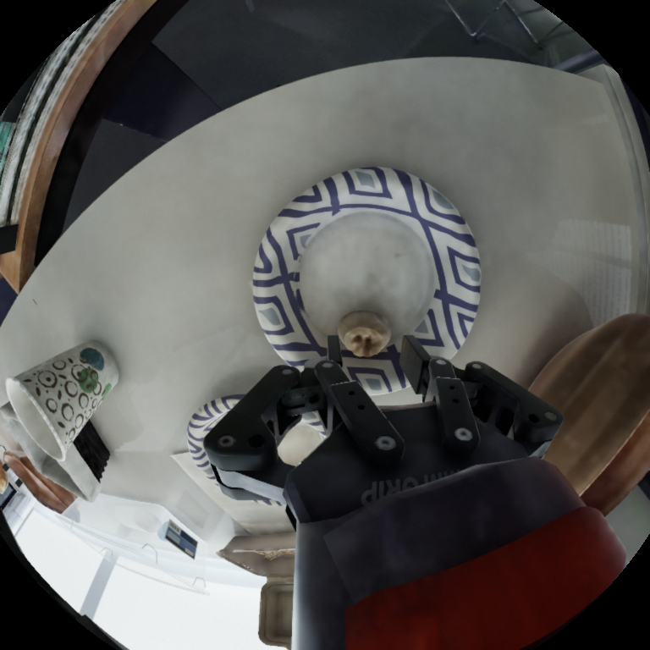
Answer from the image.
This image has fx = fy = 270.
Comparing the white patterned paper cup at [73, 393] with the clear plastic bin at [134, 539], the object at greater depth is the clear plastic bin.
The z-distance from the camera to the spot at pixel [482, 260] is 18.4 cm.
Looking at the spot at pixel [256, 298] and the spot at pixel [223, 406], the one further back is the spot at pixel [223, 406].
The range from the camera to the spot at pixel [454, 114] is 14.2 cm.
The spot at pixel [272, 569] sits 35.4 cm from the camera.
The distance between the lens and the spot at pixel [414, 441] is 7.7 cm.
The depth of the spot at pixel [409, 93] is 13.8 cm.
